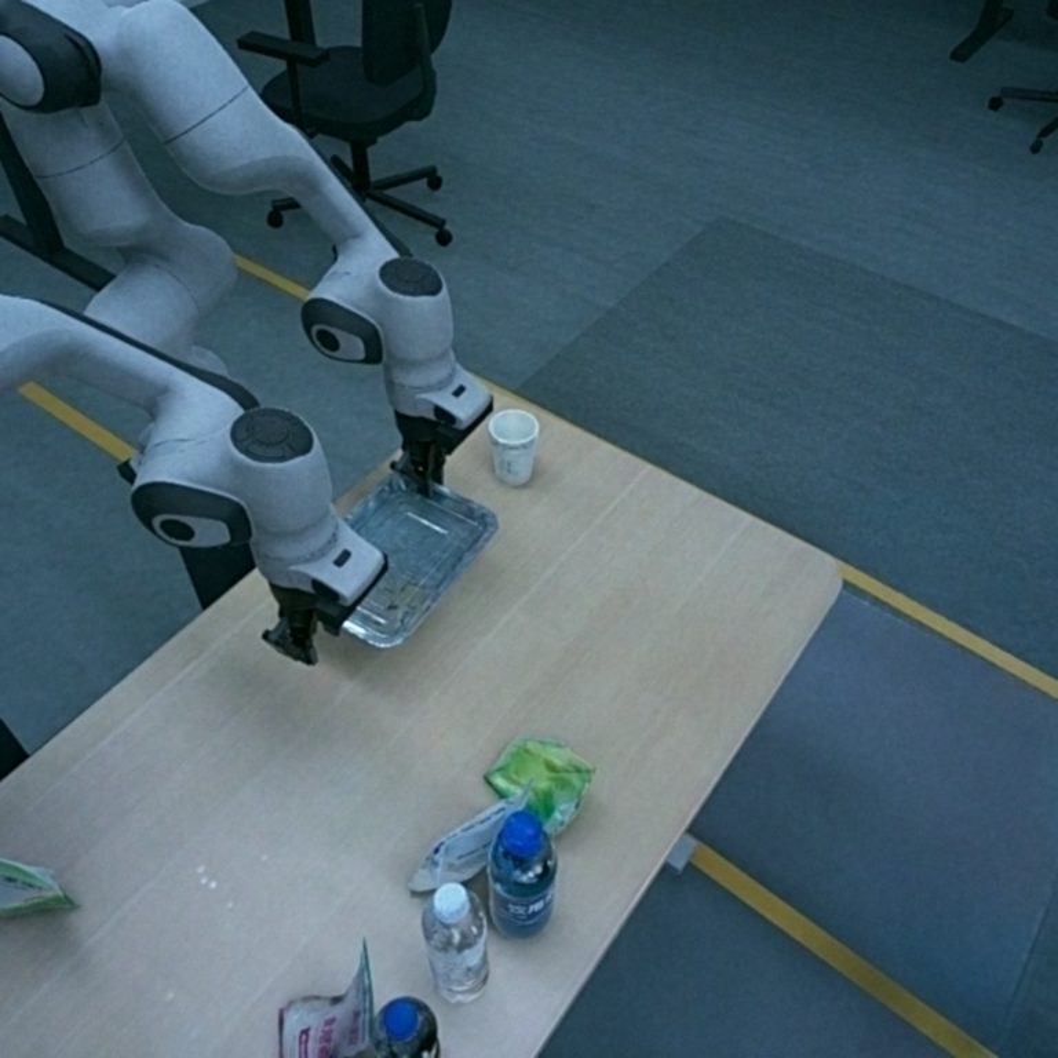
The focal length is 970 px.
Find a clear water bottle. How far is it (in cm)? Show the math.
Pixel: (445, 942)
Endpoints: (425, 948), (485, 944)
Apparent size = √((485 − 425)² + (948 − 944)²) = 60 px
Actual size ≈ 5.7 cm
Depth = focal length × actual size / apparent size = 970 × 5.7 / 60 = 92.2 cm
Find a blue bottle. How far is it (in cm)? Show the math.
Pixel: (509, 911)
Endpoints: (489, 883), (555, 883)
Apparent size = 555 − 489 = 66 px
Actual size ≈ 6.6 cm
Depth = focal length × actual size / apparent size = 970 × 6.6 / 66 = 97.0 cm
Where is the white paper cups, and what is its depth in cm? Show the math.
Pixel: (518, 433)
Endpoints: (489, 427), (538, 427)
Apparent size = 538 − 489 = 49 px
Actual size ≈ 7.5 cm
Depth = focal length × actual size / apparent size = 970 × 7.5 / 49 = 148.5 cm
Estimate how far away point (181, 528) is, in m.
0.882
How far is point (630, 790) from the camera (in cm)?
117.8
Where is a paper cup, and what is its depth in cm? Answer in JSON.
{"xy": [520, 470], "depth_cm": 148.7}
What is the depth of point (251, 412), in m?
0.873
